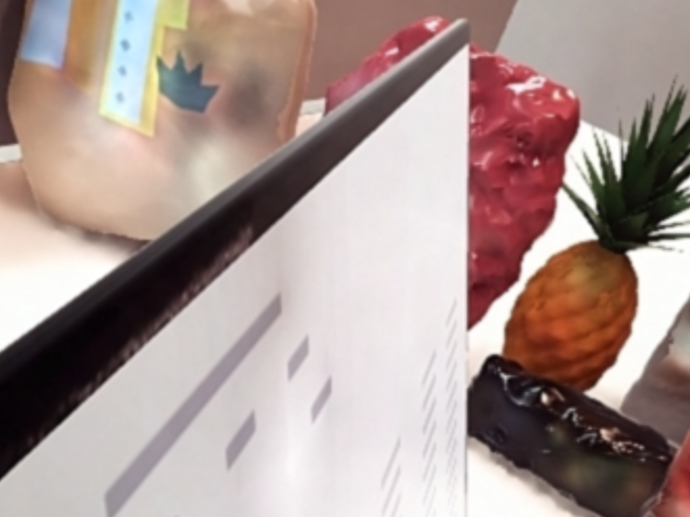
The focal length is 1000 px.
I wonder if the surface at (165,370) is further away from the camera than the pineapple located at (557,330). (yes/no)
Answer: no
Tell me the distance between the camera and the surface at (372,353). Give it in metres. Reply in plain English.
Answer: I'd say 0.232 metres.
Which is the far one, the dark snack bag located at (586,436) or the surface at (334,69)? Reply in plain English.
Answer: The surface at (334,69) is further.
From where the camera stands, is the surface at (342,30) or the surface at (163,338) closer? Reply in plain English.
Answer: The surface at (163,338) is closer.
What's farther from the viewpoint: the surface at (71,336) or the surface at (688,276)? Reply in plain English.
Answer: The surface at (688,276) sits farther back.
